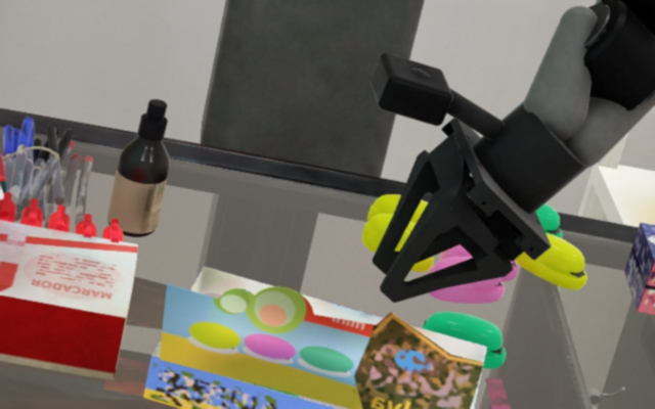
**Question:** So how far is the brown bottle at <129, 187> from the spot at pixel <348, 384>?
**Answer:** I get 0.275 metres.

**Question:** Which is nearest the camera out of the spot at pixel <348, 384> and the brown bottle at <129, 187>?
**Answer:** the spot at pixel <348, 384>

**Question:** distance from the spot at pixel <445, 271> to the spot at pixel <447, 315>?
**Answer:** Approximately 0.103 metres.

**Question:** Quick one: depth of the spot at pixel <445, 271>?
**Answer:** That's 1.148 metres.

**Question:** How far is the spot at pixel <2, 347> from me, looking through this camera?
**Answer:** About 1.123 metres from the camera.

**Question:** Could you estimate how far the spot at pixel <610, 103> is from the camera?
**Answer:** Approximately 1.136 metres.

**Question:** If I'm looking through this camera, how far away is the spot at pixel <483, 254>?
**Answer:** About 1.129 metres.

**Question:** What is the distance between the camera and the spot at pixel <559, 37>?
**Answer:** Roughly 1.128 metres.

